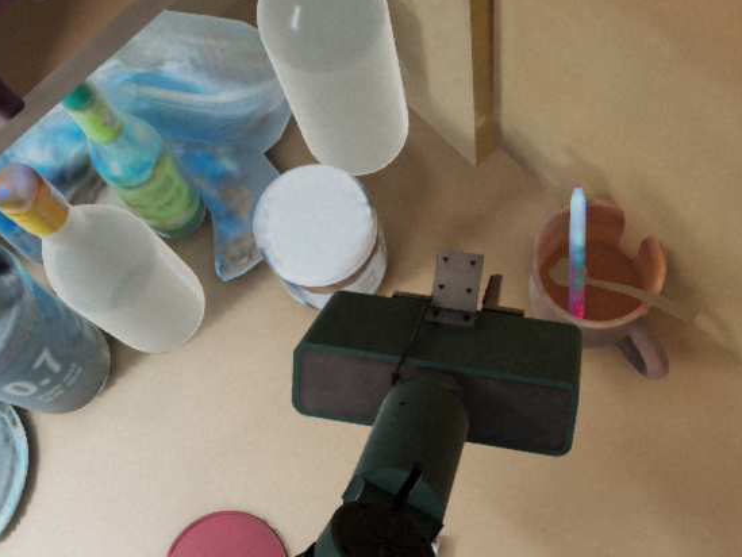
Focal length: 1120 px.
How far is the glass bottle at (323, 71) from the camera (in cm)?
77.2
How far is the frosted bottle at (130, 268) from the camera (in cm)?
73.6
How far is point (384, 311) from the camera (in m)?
0.64
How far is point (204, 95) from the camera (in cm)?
77.5
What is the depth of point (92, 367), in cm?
81.5
